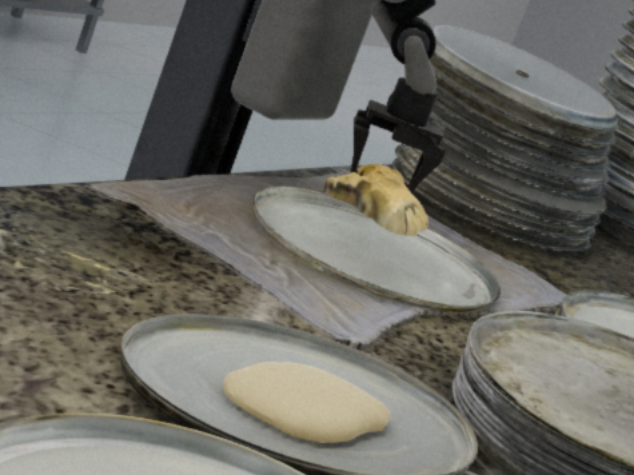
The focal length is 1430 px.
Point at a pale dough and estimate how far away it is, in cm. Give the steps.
Pixel: (308, 395)
Edge pixels: (241, 369), (366, 432)
Span in the image = √((366 - 241)² + (432 - 369)²) = 140 px
Physical span ≈ 12.9 cm
Depth = focal length · physical span / span in the image = 1430 · 12.9 / 140 = 131.8 cm
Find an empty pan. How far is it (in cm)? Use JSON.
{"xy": [622, 374], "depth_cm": 160.1}
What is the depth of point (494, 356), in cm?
151.1
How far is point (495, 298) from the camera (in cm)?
188.2
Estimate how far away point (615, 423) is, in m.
1.453
